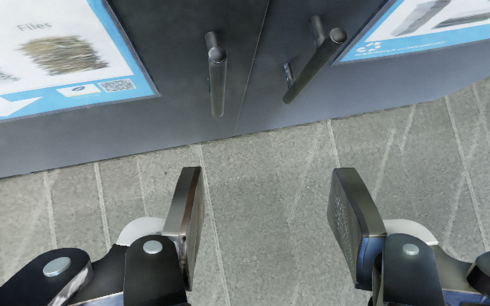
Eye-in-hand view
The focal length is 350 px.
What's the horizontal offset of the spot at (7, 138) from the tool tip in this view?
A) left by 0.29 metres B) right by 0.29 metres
A

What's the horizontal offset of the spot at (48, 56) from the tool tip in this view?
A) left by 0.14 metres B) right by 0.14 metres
A

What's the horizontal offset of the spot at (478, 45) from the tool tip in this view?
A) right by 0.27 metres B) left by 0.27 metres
A

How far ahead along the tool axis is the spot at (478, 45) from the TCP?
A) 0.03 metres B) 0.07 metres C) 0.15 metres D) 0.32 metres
D

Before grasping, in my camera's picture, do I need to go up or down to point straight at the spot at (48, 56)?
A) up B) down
A

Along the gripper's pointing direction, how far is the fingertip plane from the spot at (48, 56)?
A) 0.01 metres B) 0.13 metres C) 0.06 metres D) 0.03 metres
B

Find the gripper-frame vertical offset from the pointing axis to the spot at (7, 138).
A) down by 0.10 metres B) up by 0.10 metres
A

